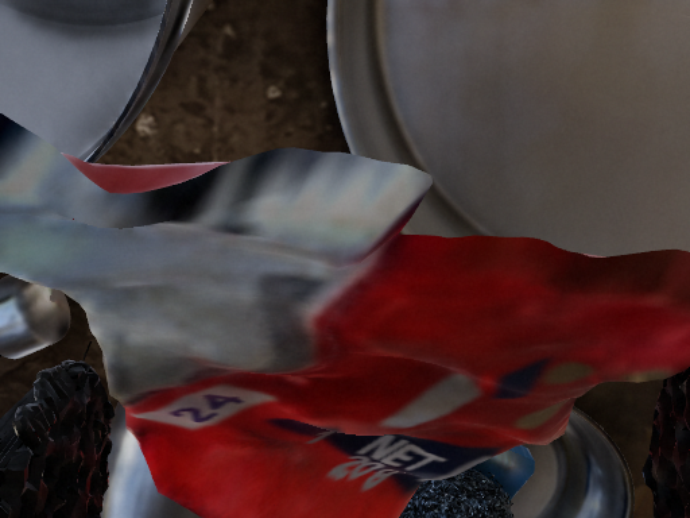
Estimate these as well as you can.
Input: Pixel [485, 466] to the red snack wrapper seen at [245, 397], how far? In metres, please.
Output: 0.299 metres
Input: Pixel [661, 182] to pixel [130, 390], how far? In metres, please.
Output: 0.292 metres
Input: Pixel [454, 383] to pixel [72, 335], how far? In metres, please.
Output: 0.327 metres
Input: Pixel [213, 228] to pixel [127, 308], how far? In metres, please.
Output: 0.027 metres
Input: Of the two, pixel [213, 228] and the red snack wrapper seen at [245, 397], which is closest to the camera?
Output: Pixel [213, 228]
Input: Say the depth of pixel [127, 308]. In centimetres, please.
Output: 8.8 centimetres
